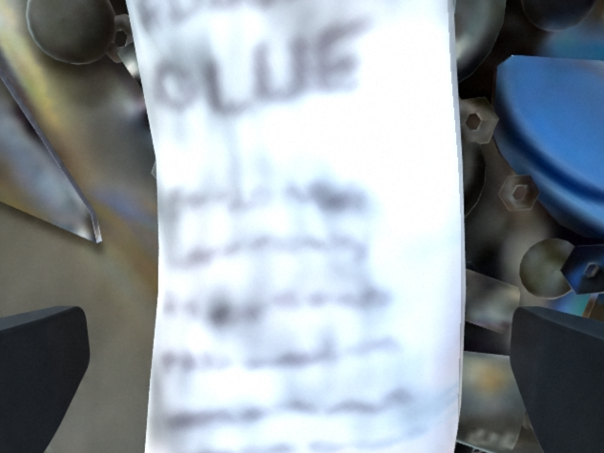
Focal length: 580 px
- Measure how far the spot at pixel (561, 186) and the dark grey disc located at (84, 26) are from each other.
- 10.0 cm
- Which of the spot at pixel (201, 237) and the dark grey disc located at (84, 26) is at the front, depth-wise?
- the spot at pixel (201, 237)
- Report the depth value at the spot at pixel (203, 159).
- 8.9 cm
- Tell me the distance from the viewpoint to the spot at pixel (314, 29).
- 7.8 cm
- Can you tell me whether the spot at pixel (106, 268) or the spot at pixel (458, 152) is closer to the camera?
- the spot at pixel (458, 152)
